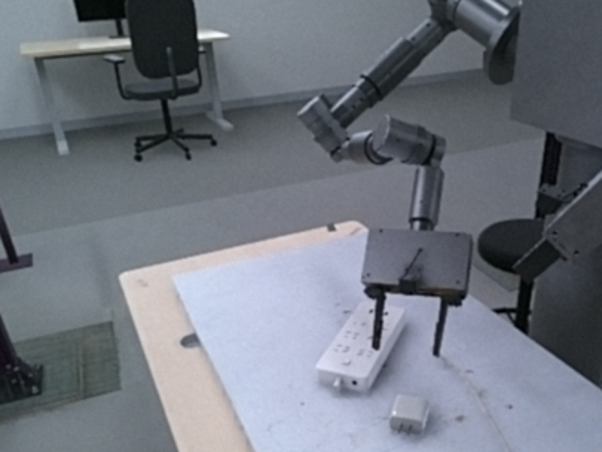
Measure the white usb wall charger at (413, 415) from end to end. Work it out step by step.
Physical size ~ 5.0 cm
Endpoints: (390, 412), (426, 418)
Size in the image = sqrt((426 - 390)**2 + (418 - 412)**2) = 36 px
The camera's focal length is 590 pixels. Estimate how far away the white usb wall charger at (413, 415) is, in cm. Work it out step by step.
Depth = focal length * physical size / size in the image = 590 * 5.0 / 36 = 81.9 cm
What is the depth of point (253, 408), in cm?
87.4
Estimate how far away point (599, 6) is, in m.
0.831
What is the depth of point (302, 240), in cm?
143.6
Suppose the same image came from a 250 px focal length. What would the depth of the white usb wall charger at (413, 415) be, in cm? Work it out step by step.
Depth = focal length * physical size / size in the image = 250 * 5.0 / 36 = 34.7 cm
